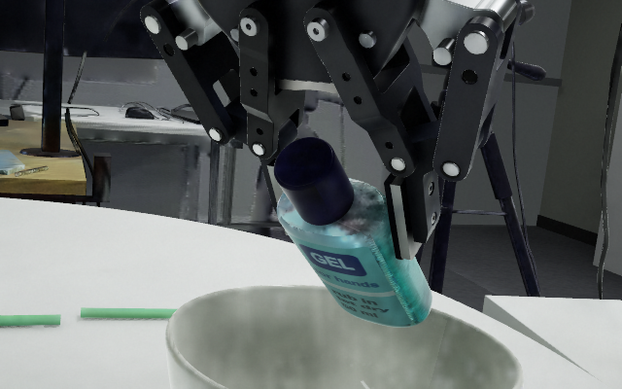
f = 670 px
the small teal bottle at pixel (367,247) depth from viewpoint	250 millimetres
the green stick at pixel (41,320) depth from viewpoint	483 millimetres
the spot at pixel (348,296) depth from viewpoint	295 millimetres
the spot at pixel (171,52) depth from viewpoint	254 millimetres
